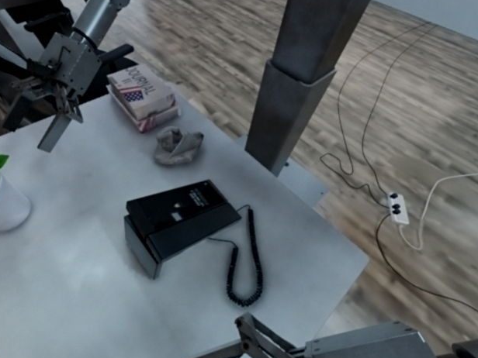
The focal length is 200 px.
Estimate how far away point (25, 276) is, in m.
0.36
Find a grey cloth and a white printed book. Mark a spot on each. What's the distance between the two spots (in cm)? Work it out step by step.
Grey cloth: pixel (183, 151), depth ~ 47.2 cm
White printed book: pixel (154, 91), depth ~ 52.3 cm
Gap in the image plane ~ 19.2 cm
Depth gap = 52.3 - 47.2 = 5.1 cm
Total distance = sqrt(gap in the image plane**2 + depth gap**2) = sqrt(19.2**2 + 5.1**2) = 19.9 cm
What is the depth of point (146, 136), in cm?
53.7
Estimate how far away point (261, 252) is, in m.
0.41
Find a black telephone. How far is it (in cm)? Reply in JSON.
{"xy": [136, 232], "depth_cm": 32.5}
